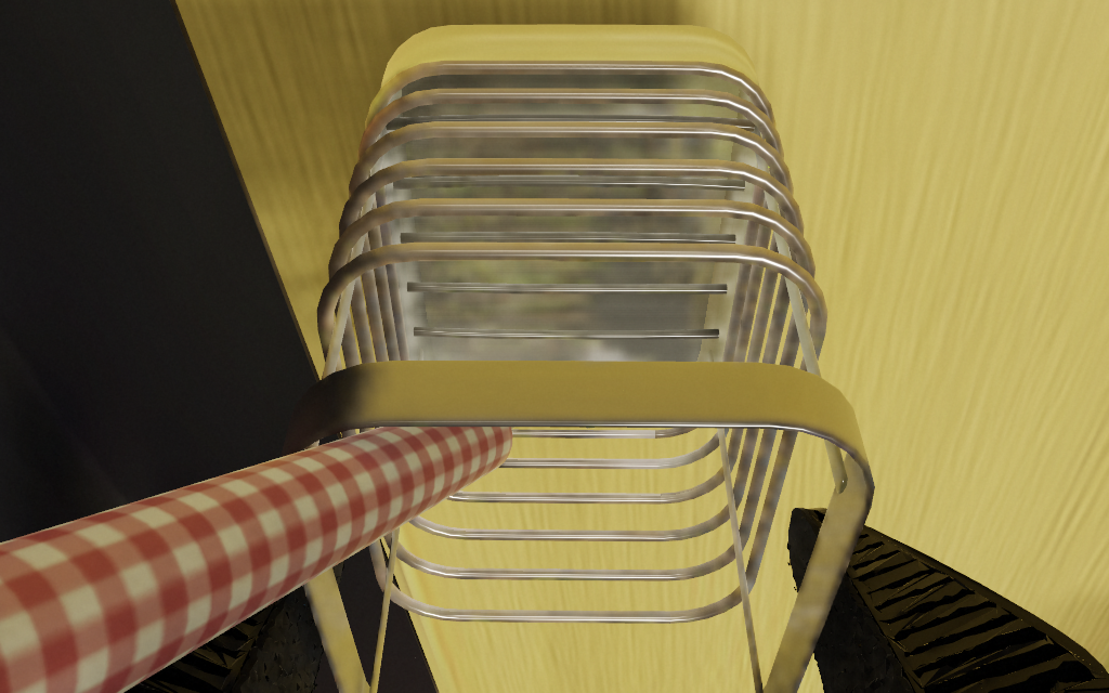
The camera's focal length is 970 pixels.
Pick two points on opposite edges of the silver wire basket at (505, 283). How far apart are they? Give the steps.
Real span: about 7.5 cm
Opposite edges: (324, 358), (818, 358)
Span in pixels = 818 - 324 = 494 px
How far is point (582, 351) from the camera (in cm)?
23.8
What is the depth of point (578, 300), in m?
0.226
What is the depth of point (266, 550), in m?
0.089
